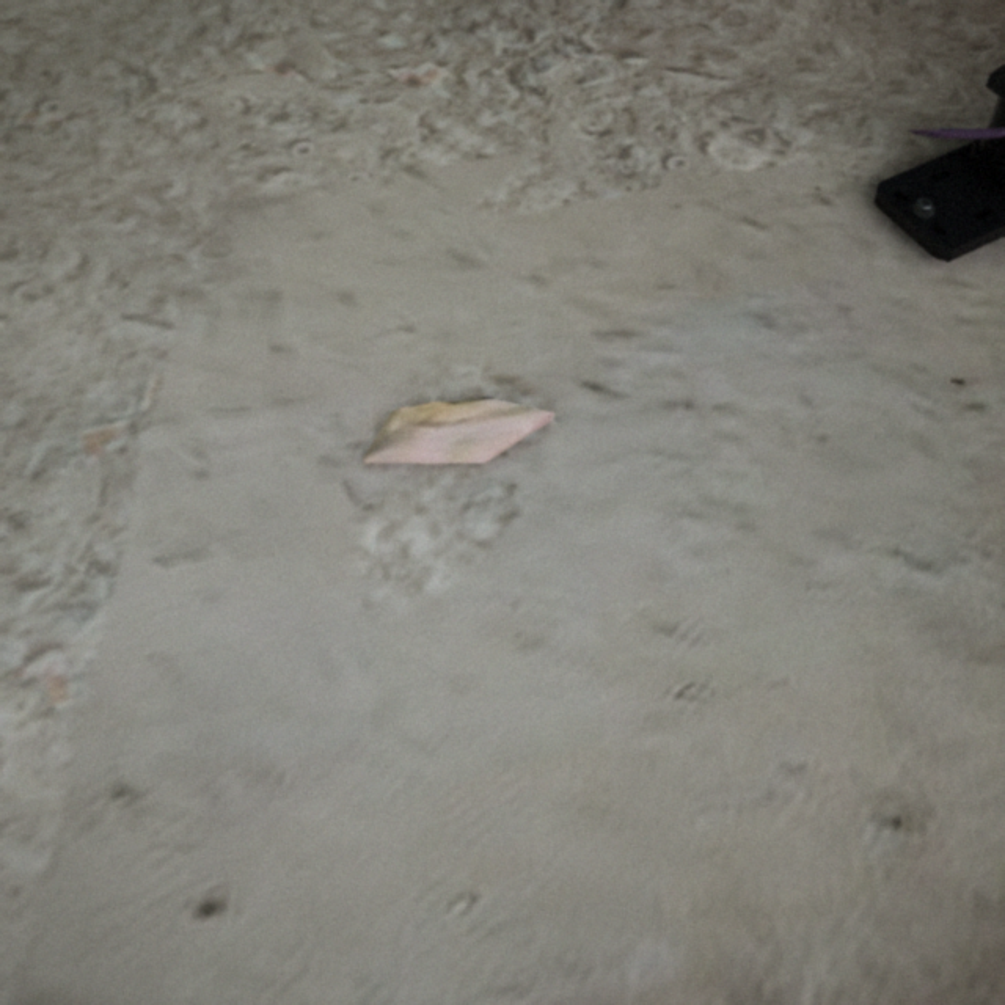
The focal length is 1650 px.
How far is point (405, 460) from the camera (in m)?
0.883
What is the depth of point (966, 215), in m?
1.014
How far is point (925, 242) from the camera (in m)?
1.004
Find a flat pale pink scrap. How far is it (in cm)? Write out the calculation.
Position in the image: (445, 427)
Edge pixels: (380, 430), (535, 430)
Span in the image = 535 - 380 = 155 px
Actual span ≈ 8.4 cm
Depth = focal length × actual span / span in the image = 1650 × 8.4 / 155 = 89.4 cm
